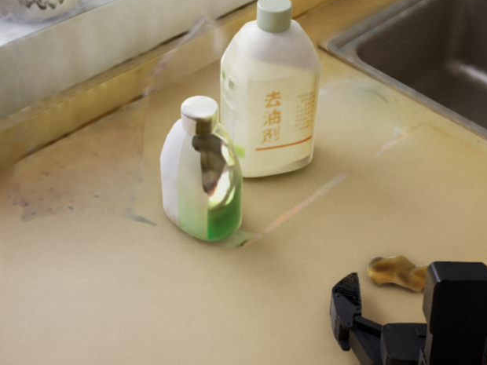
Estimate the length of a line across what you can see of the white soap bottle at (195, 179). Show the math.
Real size ≈ 8.7 cm
Endpoints: (161, 179), (242, 179)
Size in the image = 242 - 161 = 81 px
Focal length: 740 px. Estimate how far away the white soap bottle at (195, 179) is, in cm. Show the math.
Depth = focal length × real size / size in the image = 740 × 8.7 / 81 = 79.5 cm
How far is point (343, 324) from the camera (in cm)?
64.8
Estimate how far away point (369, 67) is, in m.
1.049
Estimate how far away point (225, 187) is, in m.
0.737
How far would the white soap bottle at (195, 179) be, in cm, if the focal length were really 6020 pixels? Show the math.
Depth = focal length × real size / size in the image = 6020 × 8.7 / 81 = 646.6 cm
